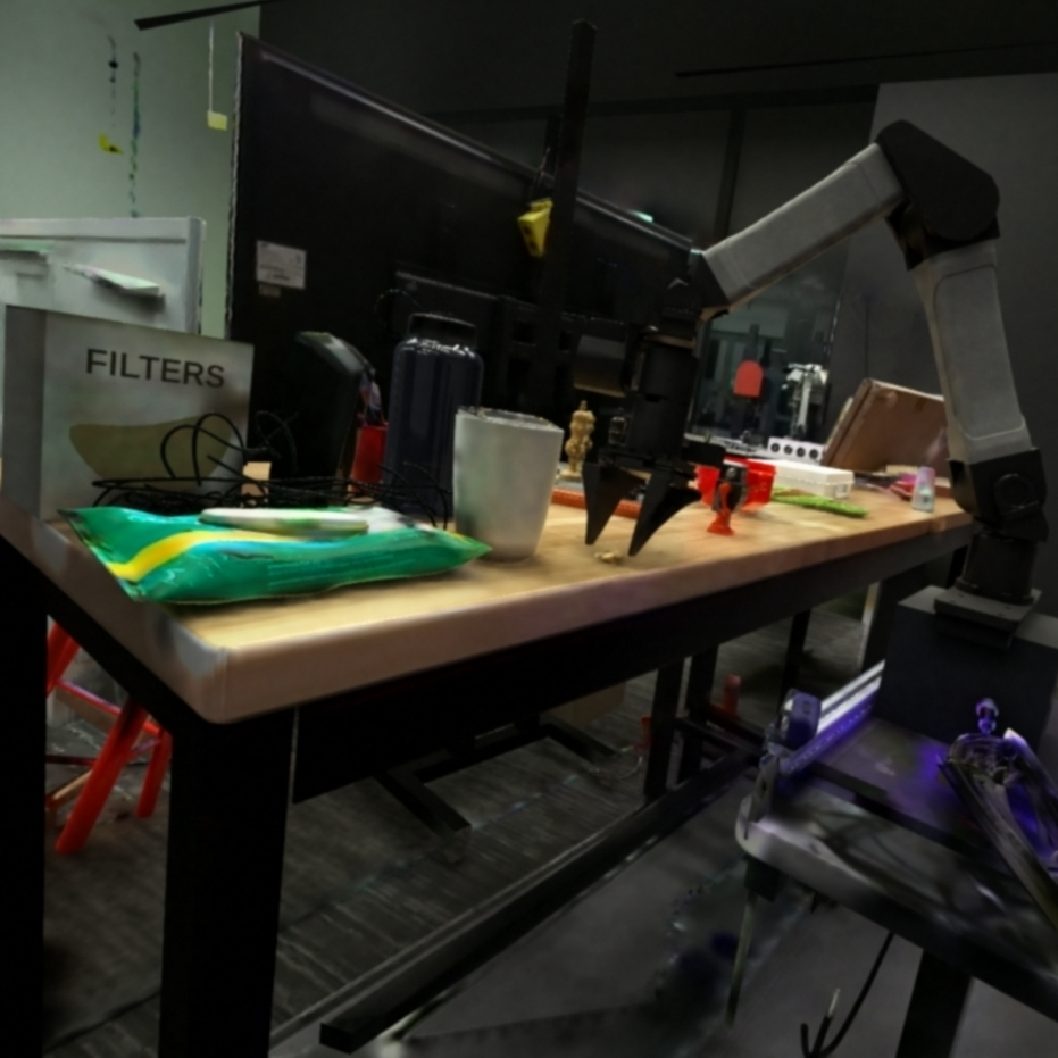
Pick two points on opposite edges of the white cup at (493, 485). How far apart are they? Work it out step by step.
True span ≈ 8.6 cm
Endpoints: (453, 480), (552, 494)
Apparent span = √((552 − 453)² + (494 − 480)²) = 100 px
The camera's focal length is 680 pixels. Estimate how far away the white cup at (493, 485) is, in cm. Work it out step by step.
Distance = focal length × true span ÷ apparent span = 680 × 8.6 ÷ 100 = 58.5 cm
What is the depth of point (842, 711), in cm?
62.4
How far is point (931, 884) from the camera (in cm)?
46.1
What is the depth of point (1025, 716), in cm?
60.9
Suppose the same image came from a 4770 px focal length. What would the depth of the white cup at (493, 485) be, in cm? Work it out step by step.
Distance = focal length × true span ÷ apparent span = 4770 × 8.6 ÷ 100 = 410.2 cm
